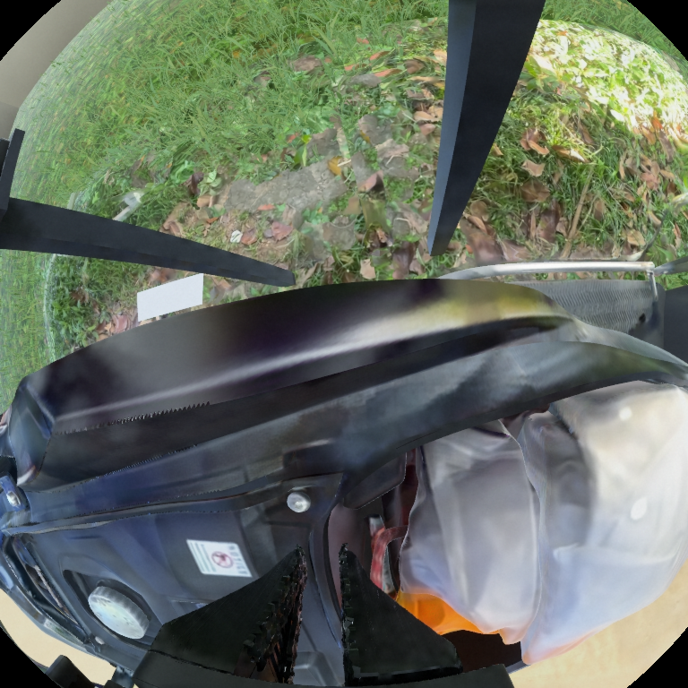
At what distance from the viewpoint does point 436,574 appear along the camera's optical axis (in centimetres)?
17.3

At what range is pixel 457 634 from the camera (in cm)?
21.3

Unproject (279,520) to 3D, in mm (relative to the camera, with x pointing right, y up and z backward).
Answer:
(-33, -90, -136)

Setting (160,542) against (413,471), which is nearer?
(160,542)

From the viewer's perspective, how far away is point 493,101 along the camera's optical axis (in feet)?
0.551

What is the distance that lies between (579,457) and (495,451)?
0.178 ft

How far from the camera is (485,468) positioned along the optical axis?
6.68 inches

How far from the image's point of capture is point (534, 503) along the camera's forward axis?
5.77 inches

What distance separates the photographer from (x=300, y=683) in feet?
0.460

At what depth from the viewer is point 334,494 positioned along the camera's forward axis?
0.417ft

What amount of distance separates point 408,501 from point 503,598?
0.147 metres

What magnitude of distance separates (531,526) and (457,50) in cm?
31.8

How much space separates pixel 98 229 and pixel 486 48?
434 millimetres

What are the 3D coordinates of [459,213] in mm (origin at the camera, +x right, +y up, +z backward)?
(195, 221, -463)

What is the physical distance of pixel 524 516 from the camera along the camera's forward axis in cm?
14.6

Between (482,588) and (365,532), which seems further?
(365,532)

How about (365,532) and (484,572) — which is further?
(365,532)
